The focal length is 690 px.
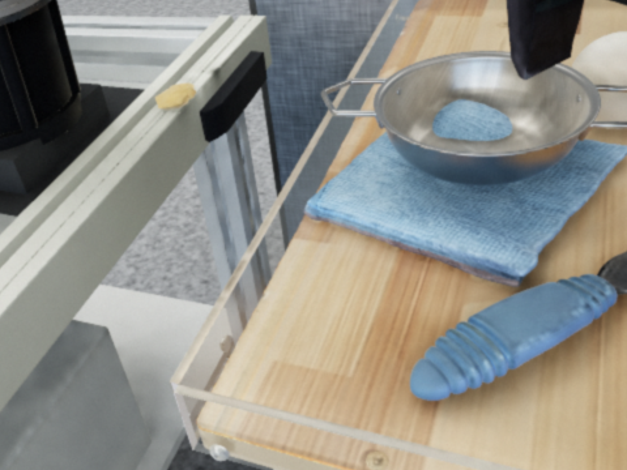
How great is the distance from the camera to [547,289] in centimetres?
25.5

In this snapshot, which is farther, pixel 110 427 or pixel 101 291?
pixel 101 291

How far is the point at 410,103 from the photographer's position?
359 mm

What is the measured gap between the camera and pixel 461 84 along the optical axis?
0.366m

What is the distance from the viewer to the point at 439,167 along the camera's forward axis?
0.304m

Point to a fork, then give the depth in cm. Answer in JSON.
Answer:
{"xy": [483, 333], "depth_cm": 24.0}

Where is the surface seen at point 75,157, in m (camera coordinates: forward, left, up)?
(0.387, 0.138, 0.045)

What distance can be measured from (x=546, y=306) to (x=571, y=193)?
3.27 inches

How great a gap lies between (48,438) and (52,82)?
261 millimetres

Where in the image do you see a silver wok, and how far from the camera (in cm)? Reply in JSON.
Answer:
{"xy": [483, 77], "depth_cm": 36.4}

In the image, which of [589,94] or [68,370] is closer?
[589,94]

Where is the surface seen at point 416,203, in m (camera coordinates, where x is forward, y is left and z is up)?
(0.314, -0.046, 0.014)

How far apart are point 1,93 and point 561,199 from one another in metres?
0.276

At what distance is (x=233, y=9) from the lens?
200.8 cm

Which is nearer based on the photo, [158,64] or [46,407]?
[46,407]

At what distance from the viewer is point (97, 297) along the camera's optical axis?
2.609 feet

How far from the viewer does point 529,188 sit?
317 millimetres

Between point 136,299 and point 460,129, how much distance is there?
0.531 meters

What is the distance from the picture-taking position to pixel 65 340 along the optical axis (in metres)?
0.524
